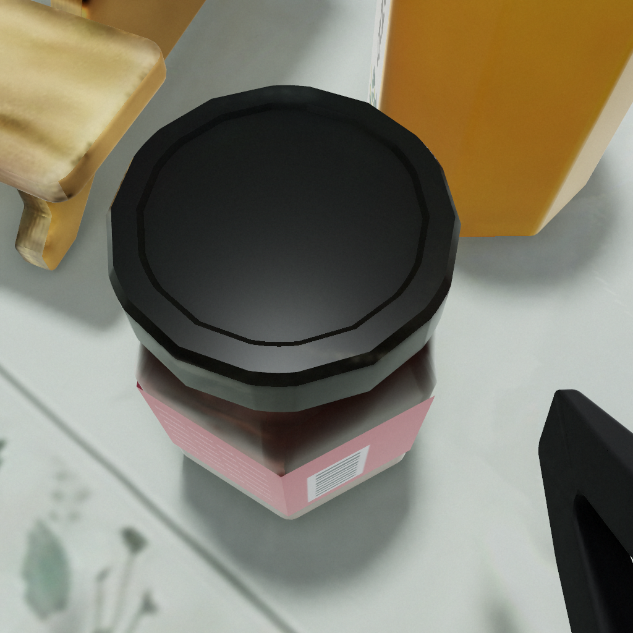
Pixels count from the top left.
Input: Current distance from fingertips to pixel (397, 279)?
Output: I estimate 3.0 centimeters.
Input: Is pixel (180, 428) located on the left relative to the gripper in this image?
Output: yes
Input: How much space is there between your fingertips and pixel (86, 115)?
Output: About 9.1 centimeters.
Input: If we only count the gripper's forward direction, how far is pixel (180, 428) from the fingertips?
Output: 2.3 centimeters more.
